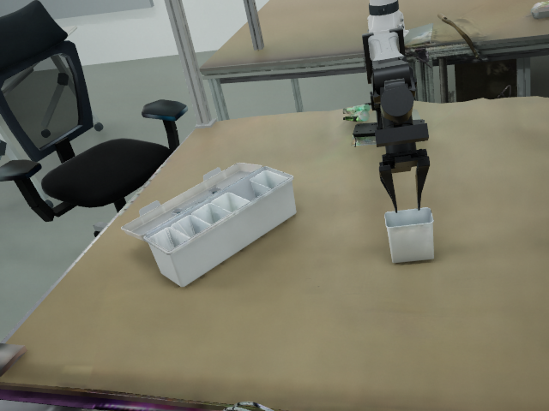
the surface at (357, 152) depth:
1.64 m
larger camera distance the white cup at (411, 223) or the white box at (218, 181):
The white box
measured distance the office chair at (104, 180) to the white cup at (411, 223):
1.61 m
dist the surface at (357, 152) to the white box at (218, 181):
0.40 m
